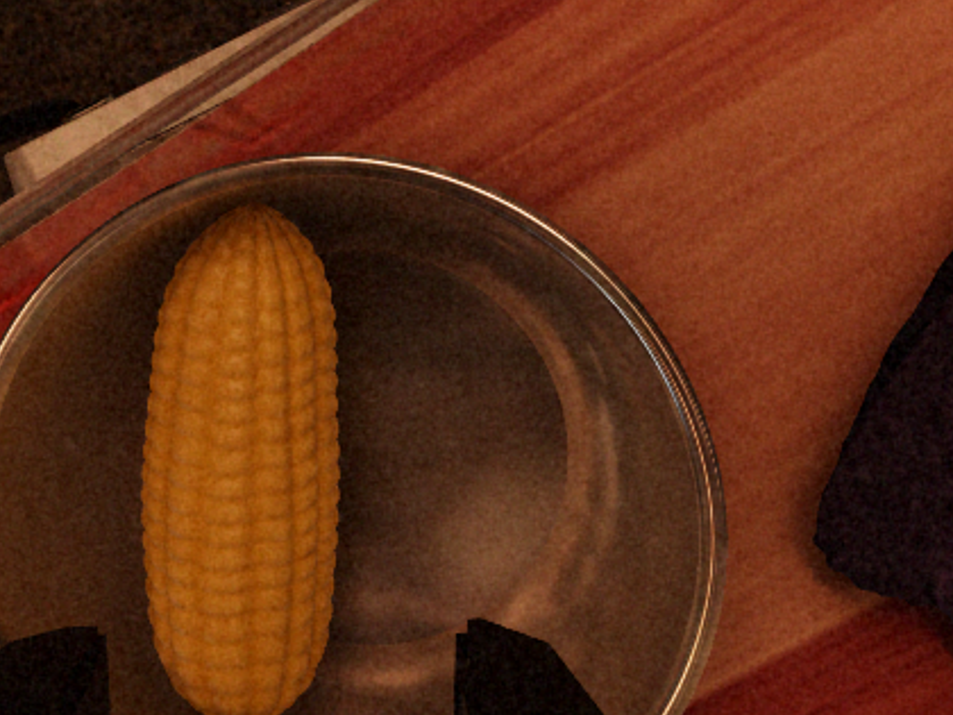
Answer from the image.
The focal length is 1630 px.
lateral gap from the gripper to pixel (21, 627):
0.04m to the left
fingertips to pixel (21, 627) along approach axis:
0.06m
